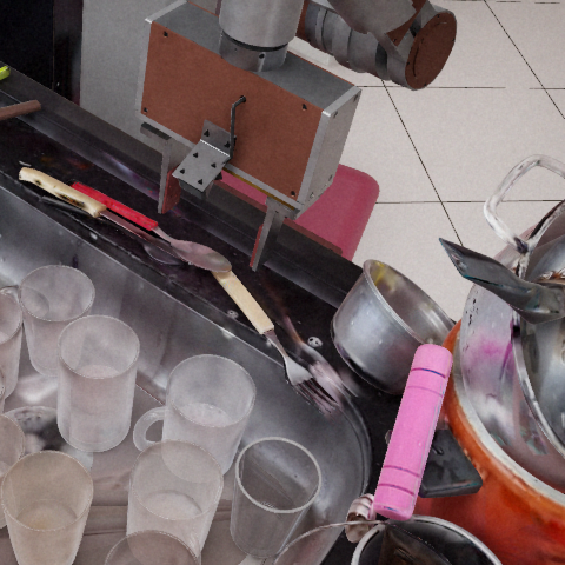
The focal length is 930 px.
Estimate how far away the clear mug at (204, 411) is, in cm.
80.8
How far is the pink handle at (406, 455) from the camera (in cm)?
57.9
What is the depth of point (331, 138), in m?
0.619
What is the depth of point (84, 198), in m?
0.897
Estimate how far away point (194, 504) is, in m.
0.805
